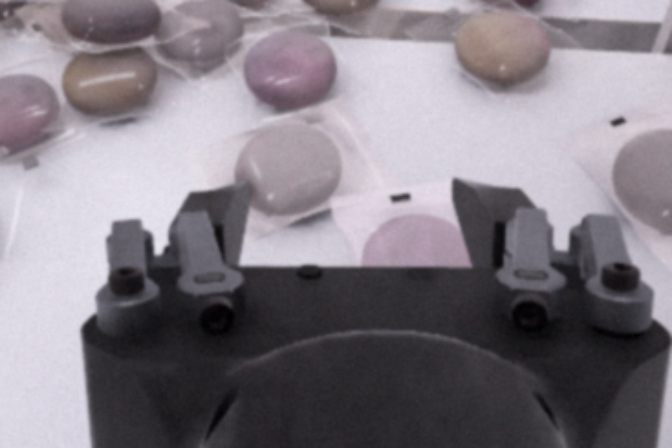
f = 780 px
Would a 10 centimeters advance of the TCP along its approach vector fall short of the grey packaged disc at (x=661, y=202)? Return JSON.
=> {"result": false}
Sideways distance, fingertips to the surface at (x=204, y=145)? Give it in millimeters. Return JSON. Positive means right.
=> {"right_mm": -65}
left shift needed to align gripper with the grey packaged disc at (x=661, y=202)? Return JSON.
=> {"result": false}
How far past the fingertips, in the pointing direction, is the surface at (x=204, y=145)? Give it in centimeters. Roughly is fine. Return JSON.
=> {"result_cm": 13}
